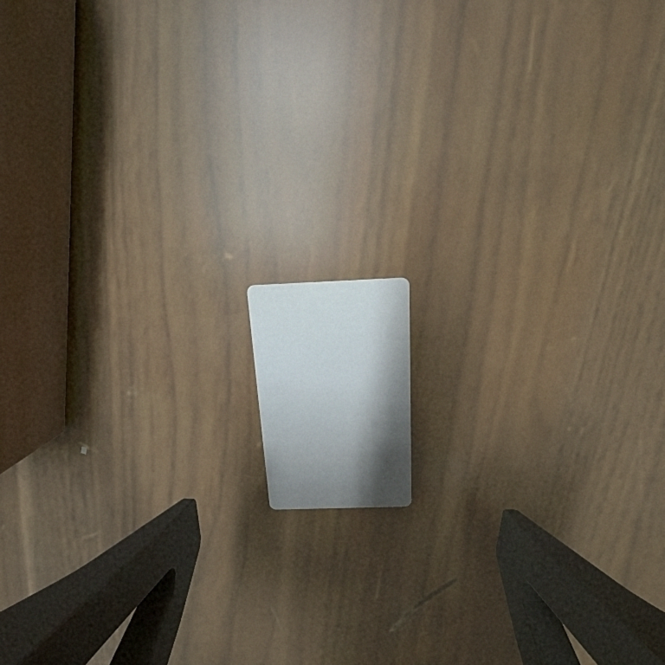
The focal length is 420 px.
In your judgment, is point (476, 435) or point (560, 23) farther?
point (476, 435)

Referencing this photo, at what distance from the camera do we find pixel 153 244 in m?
0.14

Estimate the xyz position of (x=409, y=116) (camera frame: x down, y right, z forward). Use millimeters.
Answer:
(-66, 24, 129)

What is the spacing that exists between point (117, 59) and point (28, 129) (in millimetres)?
35

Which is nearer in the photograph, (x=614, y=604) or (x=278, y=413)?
(x=614, y=604)

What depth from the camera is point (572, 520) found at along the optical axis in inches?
6.38

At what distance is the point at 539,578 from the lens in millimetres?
80

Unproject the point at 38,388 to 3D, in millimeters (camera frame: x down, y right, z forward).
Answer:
(18, -96, 138)

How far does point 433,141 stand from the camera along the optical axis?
0.13m

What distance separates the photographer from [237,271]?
0.14 metres

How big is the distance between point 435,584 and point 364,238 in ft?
0.46

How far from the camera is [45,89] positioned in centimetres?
11.7

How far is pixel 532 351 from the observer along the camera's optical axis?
5.73 inches

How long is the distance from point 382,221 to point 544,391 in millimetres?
83

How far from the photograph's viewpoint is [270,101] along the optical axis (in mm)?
129

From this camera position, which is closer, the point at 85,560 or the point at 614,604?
the point at 614,604

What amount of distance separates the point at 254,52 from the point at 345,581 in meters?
0.19
